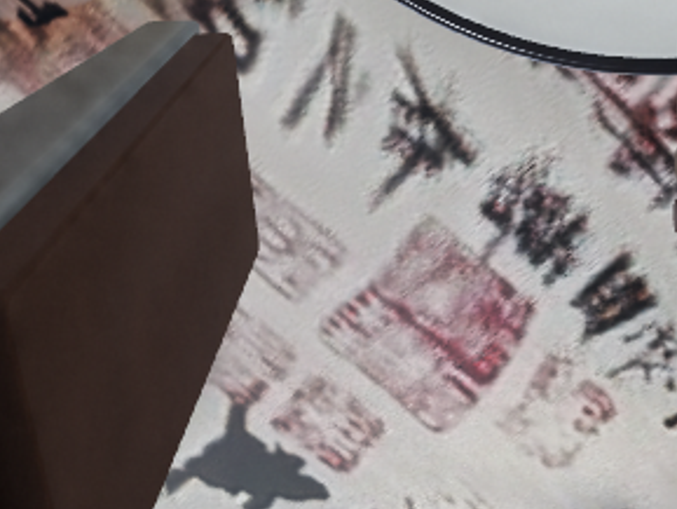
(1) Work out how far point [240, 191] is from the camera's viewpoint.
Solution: 3.8 in
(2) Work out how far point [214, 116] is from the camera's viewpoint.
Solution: 3.5 in
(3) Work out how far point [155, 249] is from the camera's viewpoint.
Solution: 2.8 in
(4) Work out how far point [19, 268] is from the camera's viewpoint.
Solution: 2.0 in
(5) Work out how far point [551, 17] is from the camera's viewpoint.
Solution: 5.3 in
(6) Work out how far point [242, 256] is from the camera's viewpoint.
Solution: 3.8 in
